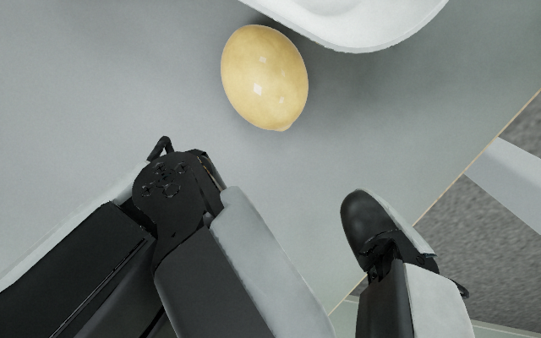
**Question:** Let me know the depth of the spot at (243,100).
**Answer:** 6.6 inches

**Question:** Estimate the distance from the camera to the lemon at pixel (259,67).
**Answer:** 6.0 inches

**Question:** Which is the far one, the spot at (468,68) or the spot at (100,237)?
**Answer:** the spot at (468,68)

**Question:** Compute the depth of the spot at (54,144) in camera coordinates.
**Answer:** 10.1 inches

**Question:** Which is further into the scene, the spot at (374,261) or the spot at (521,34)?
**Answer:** the spot at (521,34)

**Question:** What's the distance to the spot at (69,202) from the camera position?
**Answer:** 11.9 inches

